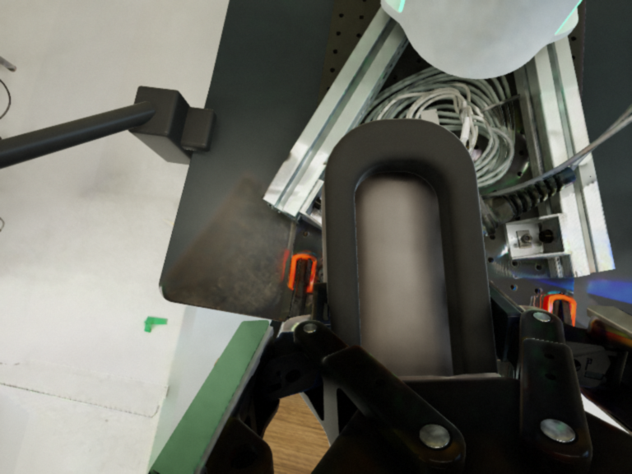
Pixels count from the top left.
- How far off is the surface at (420, 391) from whoever took this picture?
- 92 millimeters
- I'm wondering how far the surface at (121, 104) is from the surface at (352, 354).
- 1454 millimeters
- Is the distance from the camera to the surface at (121, 104) smaller than the distance from the camera to the surface at (245, 208)? Write 1 for yes and 0 for no.
- 0
- distance from camera to the surface at (352, 354)?
- 99 millimeters
- Guess how far the surface at (231, 153) is from the lens.
- 420 millimeters
- Straight-line distance, the surface at (61, 462) to the surface at (39, 307)?
- 491 millimeters
- Is the surface at (39, 307) less than 3000 millimeters away from where the picture was taken? Write 1 for yes and 0 for no.
- 1
- Looking at this photo, what's the depth of the surface at (61, 462)?
- 1078 millimeters
